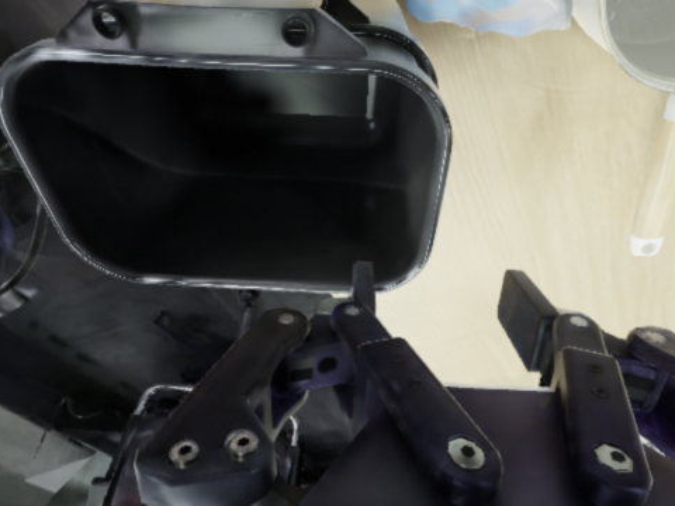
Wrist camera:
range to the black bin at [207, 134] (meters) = 0.35
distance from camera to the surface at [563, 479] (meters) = 0.07
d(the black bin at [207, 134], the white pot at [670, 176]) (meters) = 0.37
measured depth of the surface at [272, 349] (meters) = 0.11
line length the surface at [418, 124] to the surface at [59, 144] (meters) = 0.18
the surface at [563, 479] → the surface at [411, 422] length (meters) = 0.03
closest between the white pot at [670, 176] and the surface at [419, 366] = surface at [419, 366]
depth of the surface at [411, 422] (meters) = 0.08
